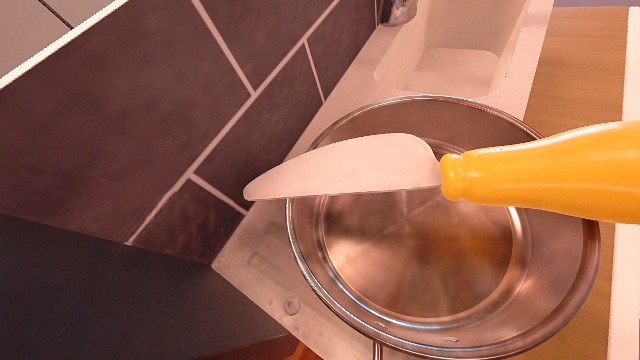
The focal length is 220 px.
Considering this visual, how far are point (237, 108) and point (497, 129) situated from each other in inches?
4.29

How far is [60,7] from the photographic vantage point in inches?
14.51

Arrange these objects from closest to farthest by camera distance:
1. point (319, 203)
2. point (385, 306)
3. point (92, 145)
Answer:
point (92, 145)
point (385, 306)
point (319, 203)

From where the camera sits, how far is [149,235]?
0.279 ft

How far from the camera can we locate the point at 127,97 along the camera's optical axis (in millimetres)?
66

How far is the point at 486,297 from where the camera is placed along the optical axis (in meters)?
0.079

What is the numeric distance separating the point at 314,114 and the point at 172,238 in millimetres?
109

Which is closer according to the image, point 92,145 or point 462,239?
point 92,145

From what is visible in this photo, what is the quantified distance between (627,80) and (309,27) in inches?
12.19

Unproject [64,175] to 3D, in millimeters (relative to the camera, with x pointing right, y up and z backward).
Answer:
(-70, 1, -60)

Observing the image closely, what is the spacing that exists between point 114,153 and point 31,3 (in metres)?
0.549

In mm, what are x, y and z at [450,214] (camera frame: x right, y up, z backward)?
(57, -15, -96)

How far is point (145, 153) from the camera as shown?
75mm

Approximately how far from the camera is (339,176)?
0.266ft

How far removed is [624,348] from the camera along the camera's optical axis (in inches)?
5.06

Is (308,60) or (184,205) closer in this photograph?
(184,205)

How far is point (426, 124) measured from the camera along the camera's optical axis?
106 millimetres

